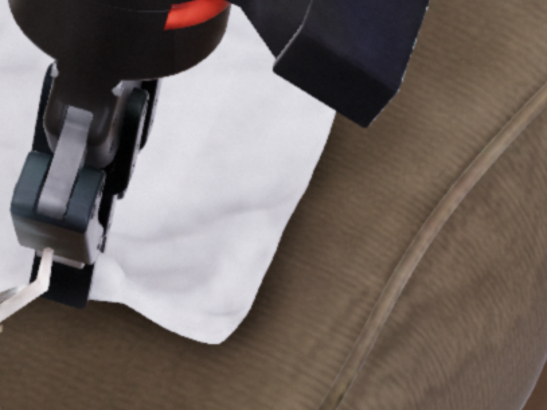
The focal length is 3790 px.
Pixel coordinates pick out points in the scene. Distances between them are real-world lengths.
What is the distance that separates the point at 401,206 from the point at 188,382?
113mm

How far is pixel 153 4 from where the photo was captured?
1217 millimetres

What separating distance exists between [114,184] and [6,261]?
0.285ft

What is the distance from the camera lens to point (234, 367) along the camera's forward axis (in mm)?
1357

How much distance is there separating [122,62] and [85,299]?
0.440 ft

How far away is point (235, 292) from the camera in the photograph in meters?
1.360

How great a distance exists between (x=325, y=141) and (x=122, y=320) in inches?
4.12

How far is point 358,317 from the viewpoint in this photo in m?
1.371

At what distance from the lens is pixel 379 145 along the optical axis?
4.674 feet

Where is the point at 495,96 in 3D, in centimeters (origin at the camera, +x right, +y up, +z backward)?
(8.4, 4.1, -144.5)

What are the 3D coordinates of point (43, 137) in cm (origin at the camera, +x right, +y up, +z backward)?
(-7.8, 2.3, -128.5)

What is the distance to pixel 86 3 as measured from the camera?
3.997 feet

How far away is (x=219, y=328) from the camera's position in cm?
134.6

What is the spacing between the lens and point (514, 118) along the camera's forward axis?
1.442m

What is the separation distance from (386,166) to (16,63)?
0.146 m

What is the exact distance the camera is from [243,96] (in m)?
1.418

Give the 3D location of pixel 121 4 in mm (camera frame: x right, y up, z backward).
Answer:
(-49, 64, -1216)

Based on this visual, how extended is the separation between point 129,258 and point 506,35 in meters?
0.183
